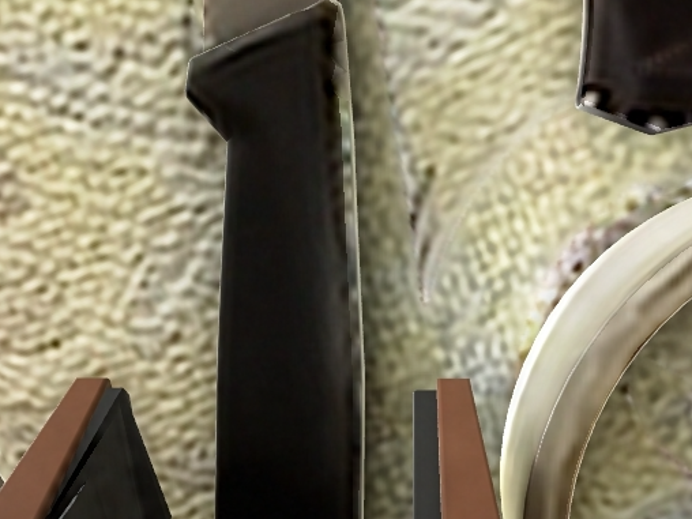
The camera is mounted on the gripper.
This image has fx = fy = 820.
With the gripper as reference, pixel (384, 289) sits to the right.
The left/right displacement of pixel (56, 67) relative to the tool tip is 3 cm left.
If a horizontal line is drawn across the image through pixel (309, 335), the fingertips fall below it.
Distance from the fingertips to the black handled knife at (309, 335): 2 cm.
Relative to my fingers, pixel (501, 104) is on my right.
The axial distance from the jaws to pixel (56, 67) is 4 cm.
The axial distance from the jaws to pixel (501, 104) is 4 cm.
